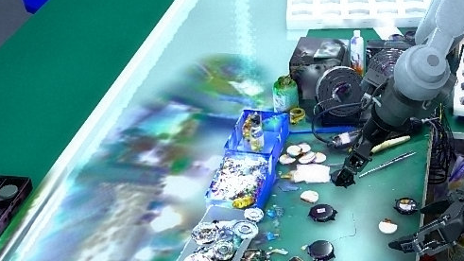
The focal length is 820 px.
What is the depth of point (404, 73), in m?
1.40
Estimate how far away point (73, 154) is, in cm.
169.9
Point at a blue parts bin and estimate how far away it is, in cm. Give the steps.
Pixel: (265, 192)
Endpoints: (212, 180), (272, 183)
Size in the image = sqrt((272 - 212)^2 + (183 - 180)^2) = 60 px
True size: about 11.9 cm
Depth = focal length * true size / size in the image = 820 * 11.9 / 60 = 162.6 cm
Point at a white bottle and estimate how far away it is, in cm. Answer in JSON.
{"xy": [356, 45], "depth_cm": 189.9}
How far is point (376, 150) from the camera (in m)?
1.73
